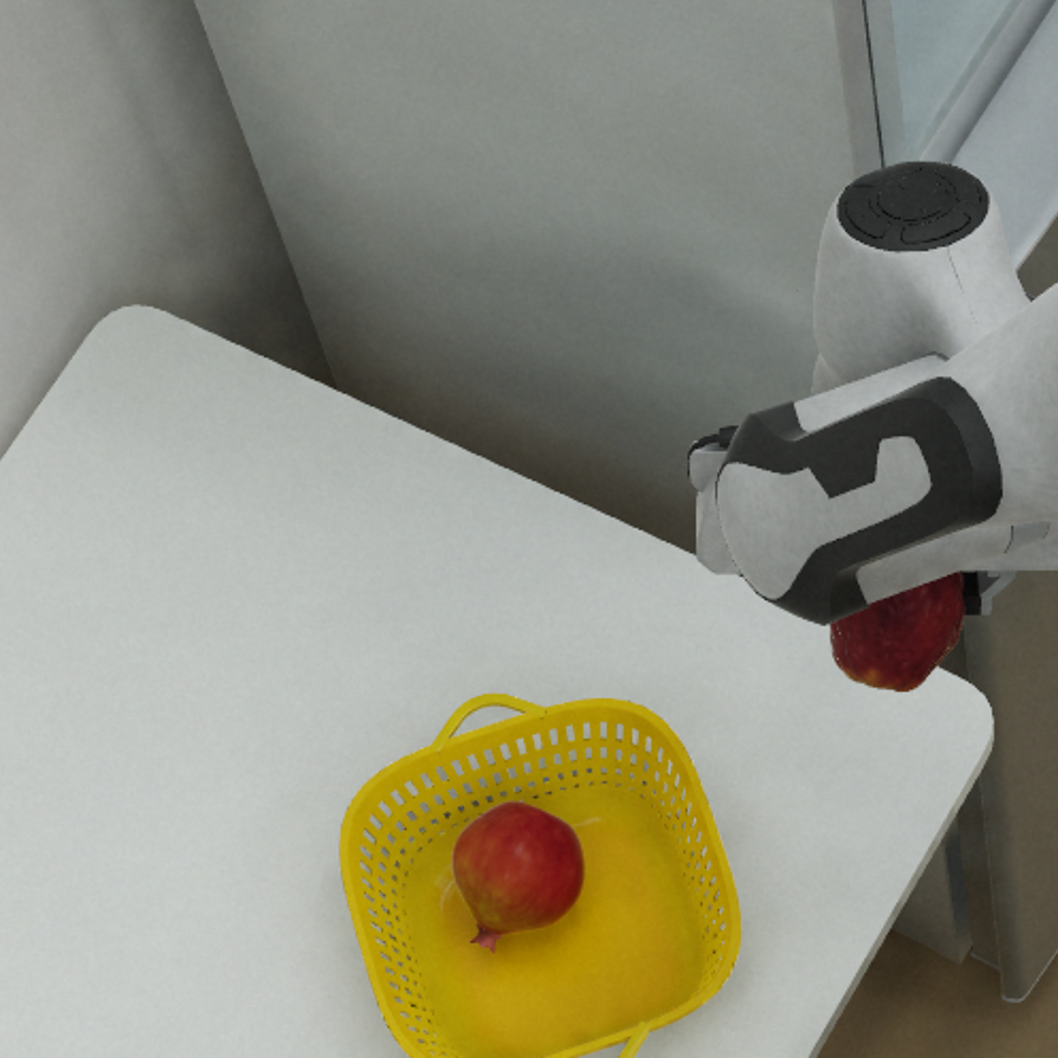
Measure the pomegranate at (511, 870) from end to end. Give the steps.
Actual size ~ 7.1 cm
Edges: (460, 896), (578, 839)
Apparent size = sqrt((578 - 460)**2 + (896 - 839)**2) = 131 px
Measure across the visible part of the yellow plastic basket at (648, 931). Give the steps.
Actual size ~ 21.1 cm
Edges: (340, 875), (731, 875)
Apparent size = 731 - 340 = 391 px
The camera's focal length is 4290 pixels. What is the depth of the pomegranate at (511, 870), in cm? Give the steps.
Depth = focal length * actual size / apparent size = 4290 * 7.1 / 131 = 232.5 cm
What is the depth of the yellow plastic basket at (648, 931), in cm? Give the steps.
Depth = focal length * actual size / apparent size = 4290 * 21.1 / 391 = 231.5 cm
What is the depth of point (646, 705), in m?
2.407
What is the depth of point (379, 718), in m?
2.426
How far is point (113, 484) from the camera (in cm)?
252.2
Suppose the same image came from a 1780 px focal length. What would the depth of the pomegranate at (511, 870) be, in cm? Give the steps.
Depth = focal length * actual size / apparent size = 1780 * 7.1 / 131 = 96.5 cm
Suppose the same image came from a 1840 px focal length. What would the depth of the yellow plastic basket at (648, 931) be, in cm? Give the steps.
Depth = focal length * actual size / apparent size = 1840 * 21.1 / 391 = 99.3 cm
